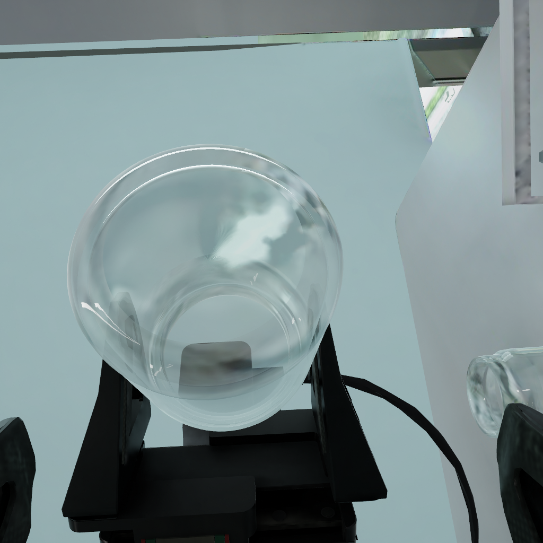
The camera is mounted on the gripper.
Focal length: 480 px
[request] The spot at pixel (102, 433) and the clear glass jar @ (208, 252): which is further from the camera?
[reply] spot at pixel (102, 433)
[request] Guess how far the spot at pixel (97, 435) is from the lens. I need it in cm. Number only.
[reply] 18
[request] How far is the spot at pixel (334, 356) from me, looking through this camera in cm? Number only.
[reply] 18
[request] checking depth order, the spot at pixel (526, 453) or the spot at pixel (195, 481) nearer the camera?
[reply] spot at pixel (526, 453)
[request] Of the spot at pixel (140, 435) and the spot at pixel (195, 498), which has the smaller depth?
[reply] spot at pixel (195, 498)
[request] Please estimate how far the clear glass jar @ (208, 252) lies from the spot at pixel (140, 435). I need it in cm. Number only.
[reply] 12
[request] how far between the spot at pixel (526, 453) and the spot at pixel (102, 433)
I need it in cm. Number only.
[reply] 15
